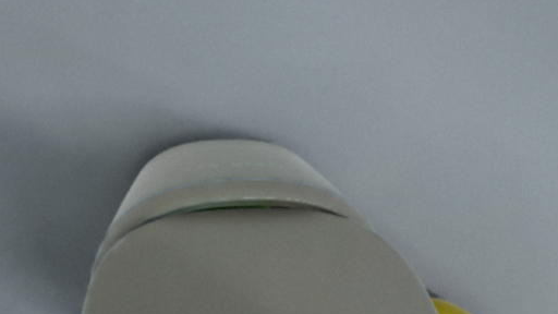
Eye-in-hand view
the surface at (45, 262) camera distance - 0.37 m.
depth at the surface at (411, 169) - 0.40 m.
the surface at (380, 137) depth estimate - 0.39 m.
